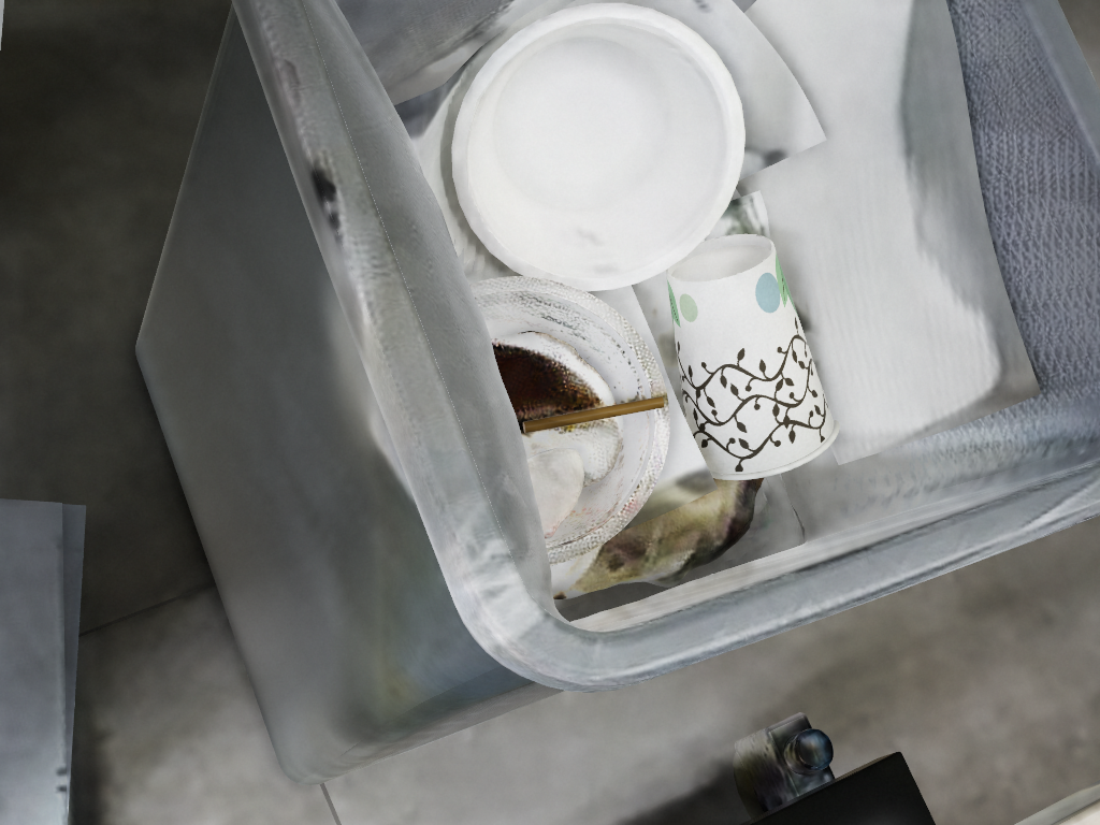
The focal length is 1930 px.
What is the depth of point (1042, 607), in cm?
149.3
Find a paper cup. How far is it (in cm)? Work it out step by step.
Location: (733, 351)
Edge pixels: (680, 380), (804, 334)
Size in pixels = sqrt((804 - 680)^2 + (380 - 334)^2) = 132 px
Physical size ≈ 7.2 cm
Distance = focal length * physical size / size in pixels = 1930 * 7.2 / 132 = 105.3 cm
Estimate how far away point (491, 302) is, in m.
1.007
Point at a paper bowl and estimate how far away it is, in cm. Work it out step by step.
Location: (601, 183)
Edge pixels: (459, 110), (738, 180)
Size in pixels = sqrt((738 - 459)^2 + (180 - 110)^2) = 288 px
Physical size ≈ 15.4 cm
Distance = focal length * physical size / size in pixels = 1930 * 15.4 / 288 = 103.2 cm
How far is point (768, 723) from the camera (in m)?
1.385
